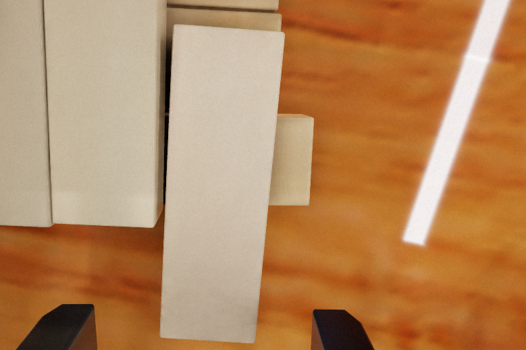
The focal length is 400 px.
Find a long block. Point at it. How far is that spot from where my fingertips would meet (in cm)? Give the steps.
Where the fingertips would meet: at (205, 343), depth ≈ 8.5 cm
Long block: at (208, 288), depth ≈ 9.6 cm
Forward = object depth − fingertip depth = 9.6 − 8.5 = 1.1 cm
Right of the fingertips ≈ 0.0 cm
Down from the fingertips ≈ -0.9 cm
Distance = √(forward² + right² + down²) = √(1.1² + 0.0² + (-0.9)²) = 1.4 cm
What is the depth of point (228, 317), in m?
0.10
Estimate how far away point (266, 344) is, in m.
0.15
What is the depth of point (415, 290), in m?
0.14
